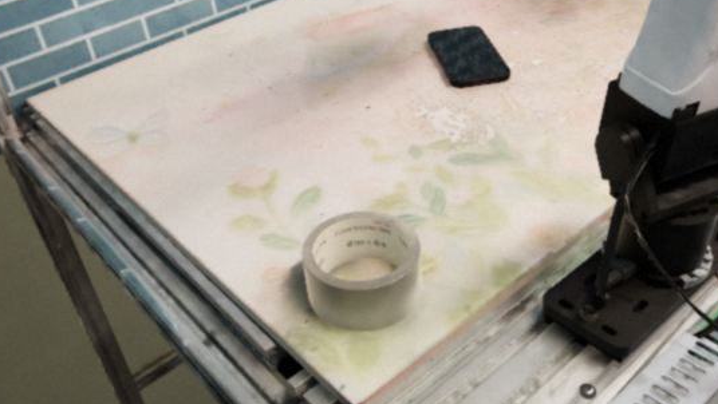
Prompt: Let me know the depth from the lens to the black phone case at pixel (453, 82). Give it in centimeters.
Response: 82.4 cm

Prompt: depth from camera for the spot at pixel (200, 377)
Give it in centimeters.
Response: 57.7 cm

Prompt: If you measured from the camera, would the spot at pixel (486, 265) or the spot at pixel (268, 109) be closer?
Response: the spot at pixel (486, 265)

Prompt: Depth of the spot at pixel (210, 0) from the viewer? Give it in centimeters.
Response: 105.8 cm

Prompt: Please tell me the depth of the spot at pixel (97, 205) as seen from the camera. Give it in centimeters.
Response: 74.6 cm

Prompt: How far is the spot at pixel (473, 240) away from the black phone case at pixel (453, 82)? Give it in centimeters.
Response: 28.5 cm

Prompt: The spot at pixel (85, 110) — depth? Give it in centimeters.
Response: 86.2 cm

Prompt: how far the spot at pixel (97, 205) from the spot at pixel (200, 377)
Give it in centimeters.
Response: 27.8 cm

